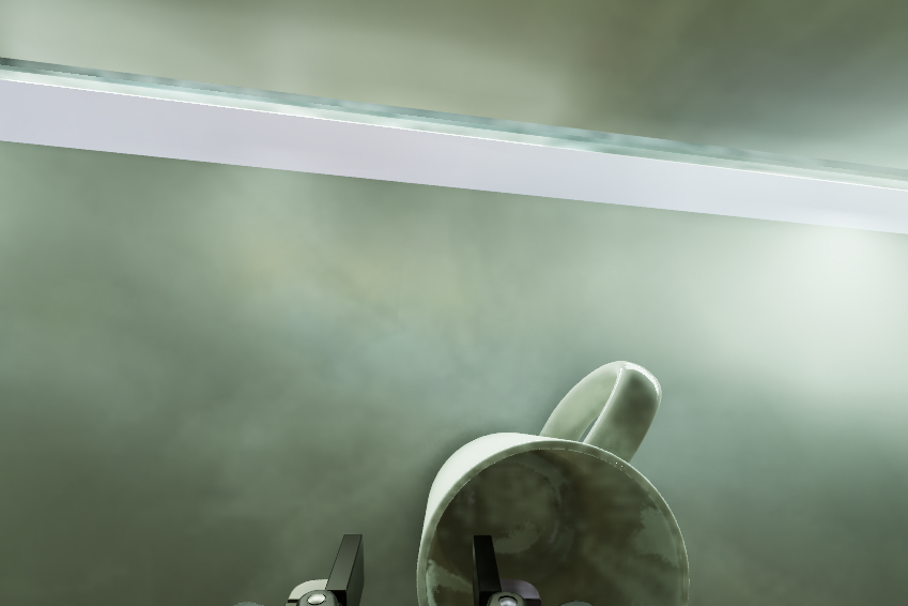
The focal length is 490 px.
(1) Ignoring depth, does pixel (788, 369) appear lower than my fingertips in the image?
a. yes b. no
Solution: b
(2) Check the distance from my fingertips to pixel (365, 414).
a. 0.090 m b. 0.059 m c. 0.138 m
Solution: a
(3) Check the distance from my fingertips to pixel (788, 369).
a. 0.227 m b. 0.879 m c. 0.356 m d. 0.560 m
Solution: a
